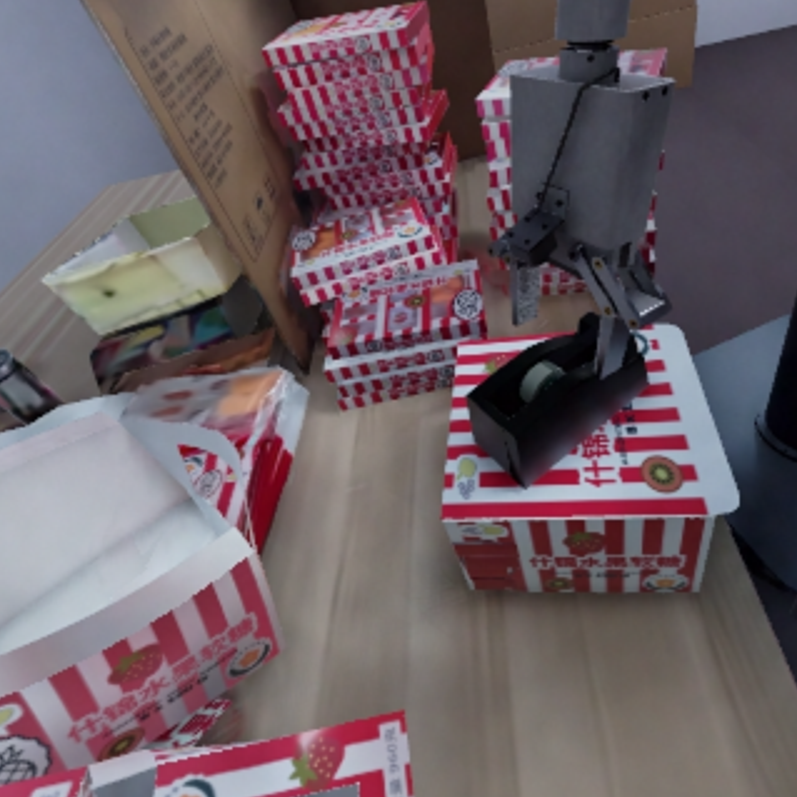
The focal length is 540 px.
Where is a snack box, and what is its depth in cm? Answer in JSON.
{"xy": [338, 31], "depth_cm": 73.9}
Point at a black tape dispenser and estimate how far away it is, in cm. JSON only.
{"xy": [570, 405], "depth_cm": 42.2}
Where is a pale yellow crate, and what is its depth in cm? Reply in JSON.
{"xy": [138, 263], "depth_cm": 66.6}
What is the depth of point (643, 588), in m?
0.481
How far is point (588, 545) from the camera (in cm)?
43.8
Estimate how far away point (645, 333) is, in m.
0.538
